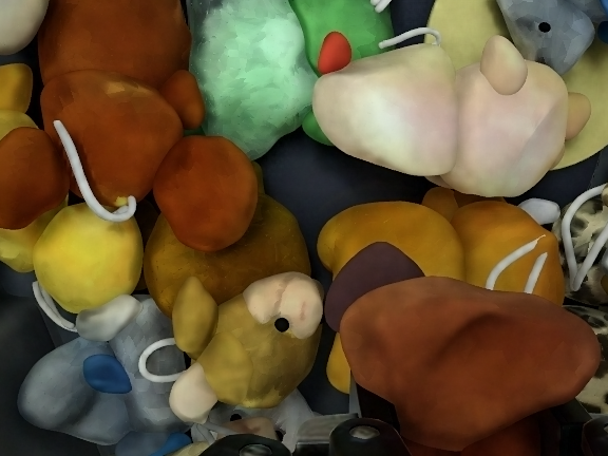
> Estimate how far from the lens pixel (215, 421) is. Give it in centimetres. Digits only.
22.0
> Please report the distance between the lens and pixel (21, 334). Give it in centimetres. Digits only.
22.0
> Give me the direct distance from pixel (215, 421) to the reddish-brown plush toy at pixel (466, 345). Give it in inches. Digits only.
4.4
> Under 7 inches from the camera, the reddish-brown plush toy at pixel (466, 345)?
Yes.
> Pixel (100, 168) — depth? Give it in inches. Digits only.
7.3
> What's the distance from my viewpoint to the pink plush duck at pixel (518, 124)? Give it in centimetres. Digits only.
18.9
